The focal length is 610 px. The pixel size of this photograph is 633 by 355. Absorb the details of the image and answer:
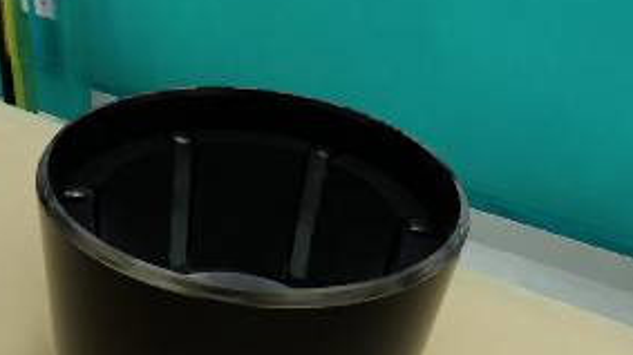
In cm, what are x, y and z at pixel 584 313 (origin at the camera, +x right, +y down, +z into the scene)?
(7.0, 3.7, 17.4)

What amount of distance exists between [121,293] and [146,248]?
57 millimetres

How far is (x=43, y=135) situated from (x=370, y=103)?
1457 millimetres

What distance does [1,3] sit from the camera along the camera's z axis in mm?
1660

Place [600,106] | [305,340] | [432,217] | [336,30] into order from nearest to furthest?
[305,340]
[432,217]
[600,106]
[336,30]

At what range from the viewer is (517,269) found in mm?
1593

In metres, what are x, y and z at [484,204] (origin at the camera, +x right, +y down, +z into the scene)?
(0.415, 0.073, 1.637)

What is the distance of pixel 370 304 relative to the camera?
79 mm

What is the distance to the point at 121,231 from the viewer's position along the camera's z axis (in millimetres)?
122

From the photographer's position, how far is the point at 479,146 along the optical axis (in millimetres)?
1584

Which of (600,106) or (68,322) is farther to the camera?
(600,106)

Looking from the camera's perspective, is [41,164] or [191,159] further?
[191,159]

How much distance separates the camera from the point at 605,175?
150.7 centimetres

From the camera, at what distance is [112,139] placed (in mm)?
120

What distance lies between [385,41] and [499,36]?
25.5 cm

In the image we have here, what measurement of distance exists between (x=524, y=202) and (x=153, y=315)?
5.275 ft

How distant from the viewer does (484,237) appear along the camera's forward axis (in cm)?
166.3

